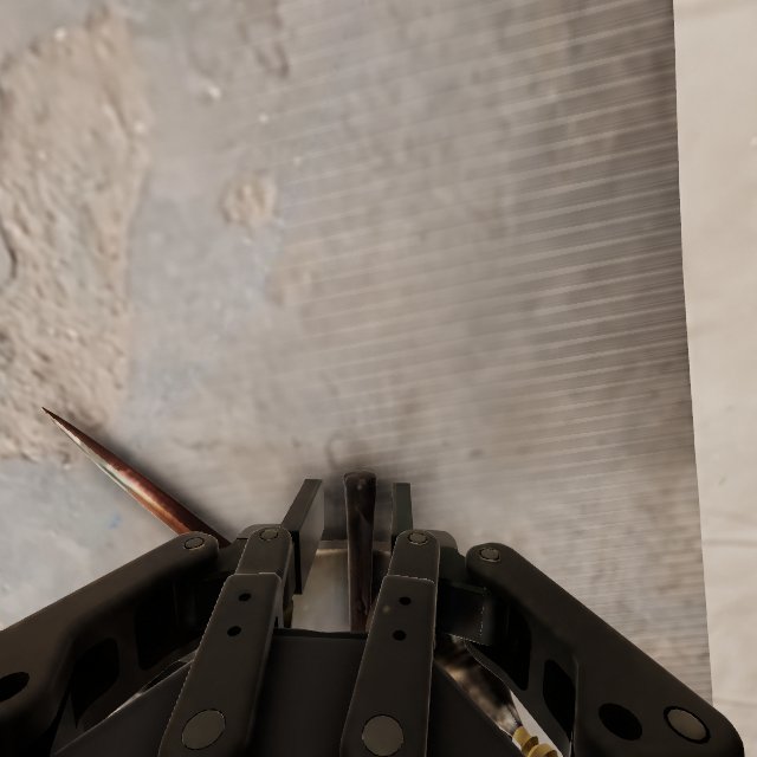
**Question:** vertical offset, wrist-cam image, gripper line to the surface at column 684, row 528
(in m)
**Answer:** 0.011 down

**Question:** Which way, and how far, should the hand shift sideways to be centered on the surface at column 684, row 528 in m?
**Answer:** 0.127 right

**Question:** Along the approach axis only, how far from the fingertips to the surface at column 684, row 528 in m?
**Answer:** 0.008

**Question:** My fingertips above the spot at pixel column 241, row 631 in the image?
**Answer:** yes

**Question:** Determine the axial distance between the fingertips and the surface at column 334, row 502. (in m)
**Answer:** 0.008

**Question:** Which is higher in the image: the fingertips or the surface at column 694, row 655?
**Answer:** the fingertips

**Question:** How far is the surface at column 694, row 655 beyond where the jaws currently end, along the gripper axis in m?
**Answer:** 0.020

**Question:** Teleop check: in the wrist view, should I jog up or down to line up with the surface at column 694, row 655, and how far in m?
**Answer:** 0.079 down

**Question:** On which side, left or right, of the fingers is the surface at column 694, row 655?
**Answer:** right

